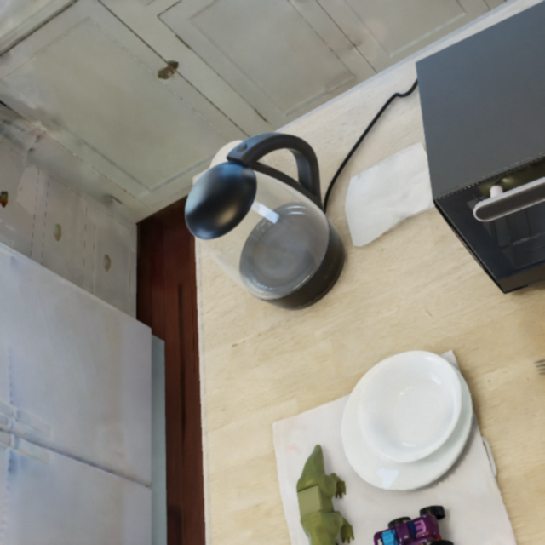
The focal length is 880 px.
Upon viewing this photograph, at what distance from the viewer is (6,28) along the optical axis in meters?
2.28

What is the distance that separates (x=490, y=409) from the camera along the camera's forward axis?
3.317 ft

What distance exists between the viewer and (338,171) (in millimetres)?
1318

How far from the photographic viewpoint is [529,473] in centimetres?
95.1

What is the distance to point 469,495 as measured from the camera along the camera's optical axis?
3.203 feet

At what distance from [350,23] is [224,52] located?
355 millimetres

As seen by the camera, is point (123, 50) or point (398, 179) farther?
point (123, 50)

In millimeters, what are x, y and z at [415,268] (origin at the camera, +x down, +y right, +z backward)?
(-5, 189, -1165)

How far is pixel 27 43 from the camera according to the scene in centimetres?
234.9

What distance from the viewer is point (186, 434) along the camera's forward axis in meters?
2.52

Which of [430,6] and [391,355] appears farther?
[430,6]

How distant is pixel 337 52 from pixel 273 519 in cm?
164.2

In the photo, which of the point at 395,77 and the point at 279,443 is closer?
the point at 279,443

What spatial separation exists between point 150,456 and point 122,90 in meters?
1.04

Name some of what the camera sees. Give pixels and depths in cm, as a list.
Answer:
- white cloth [383,192]: 123.2 cm
- green toy animal [317,487]: 103.4 cm
- bowl [412,421]: 104.9 cm
- glass electric kettle [299,256]: 116.2 cm
- power cord [326,200]: 131.1 cm

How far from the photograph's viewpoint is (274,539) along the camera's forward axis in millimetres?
1105

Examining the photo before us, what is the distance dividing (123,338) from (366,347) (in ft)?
4.95

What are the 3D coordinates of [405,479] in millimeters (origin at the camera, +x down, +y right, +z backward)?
(239, 154, -1014)
